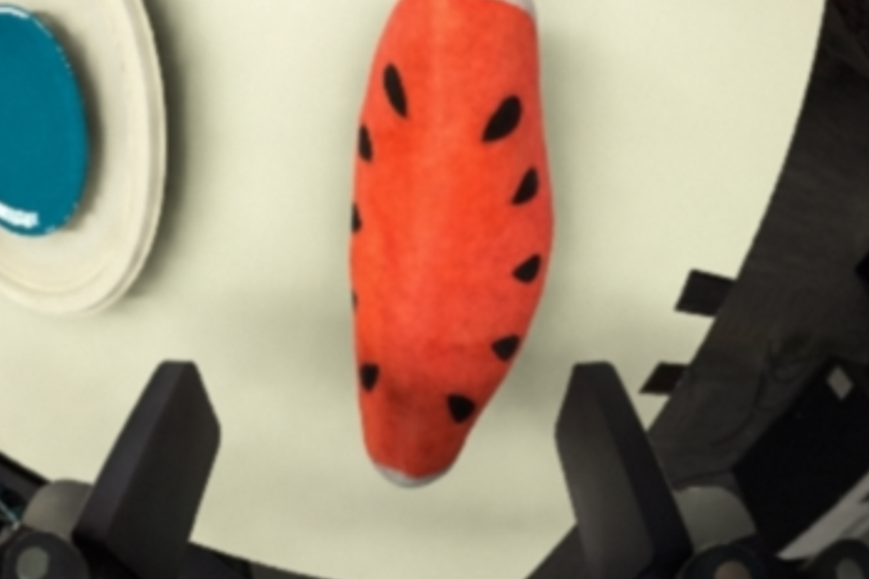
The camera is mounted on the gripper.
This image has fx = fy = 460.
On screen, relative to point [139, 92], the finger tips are lower.
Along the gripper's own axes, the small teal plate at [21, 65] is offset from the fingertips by 142 mm left, 69 mm up and 78 mm forward.
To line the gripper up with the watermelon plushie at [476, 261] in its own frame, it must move 11 mm up.
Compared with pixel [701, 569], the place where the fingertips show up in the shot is higher.
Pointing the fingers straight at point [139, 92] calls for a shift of 75 mm left and 50 mm up.
